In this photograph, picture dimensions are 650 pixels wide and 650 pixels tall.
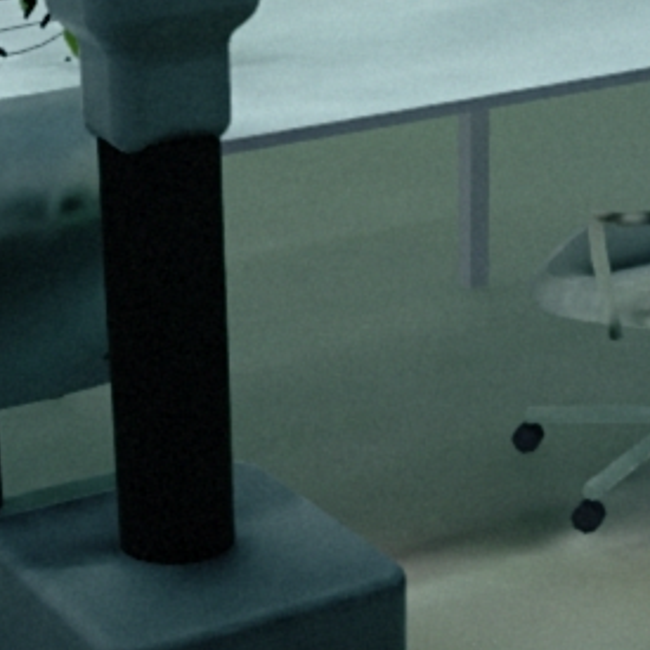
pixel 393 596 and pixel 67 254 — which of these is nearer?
pixel 393 596

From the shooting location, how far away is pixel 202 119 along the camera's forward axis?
3.092m

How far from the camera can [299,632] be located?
10.340 feet

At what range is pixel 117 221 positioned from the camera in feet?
10.260

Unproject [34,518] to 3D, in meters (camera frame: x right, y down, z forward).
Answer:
(-0.433, 0.289, 3.433)

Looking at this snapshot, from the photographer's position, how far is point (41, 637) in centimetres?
323.5

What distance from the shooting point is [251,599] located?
3.169 meters

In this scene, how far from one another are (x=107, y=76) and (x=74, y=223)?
47.6 cm

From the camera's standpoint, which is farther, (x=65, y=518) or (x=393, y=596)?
(x=65, y=518)

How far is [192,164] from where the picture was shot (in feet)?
10.148

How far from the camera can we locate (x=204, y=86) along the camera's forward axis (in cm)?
307.9

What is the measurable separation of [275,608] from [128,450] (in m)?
0.314

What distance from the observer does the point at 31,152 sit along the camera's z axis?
132.09 inches

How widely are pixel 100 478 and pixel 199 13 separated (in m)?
1.196

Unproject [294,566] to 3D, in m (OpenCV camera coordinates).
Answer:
(-0.044, 0.342, 3.264)

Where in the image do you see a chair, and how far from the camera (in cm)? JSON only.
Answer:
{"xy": [639, 268], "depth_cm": 398.2}

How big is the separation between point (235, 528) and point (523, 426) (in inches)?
41.91
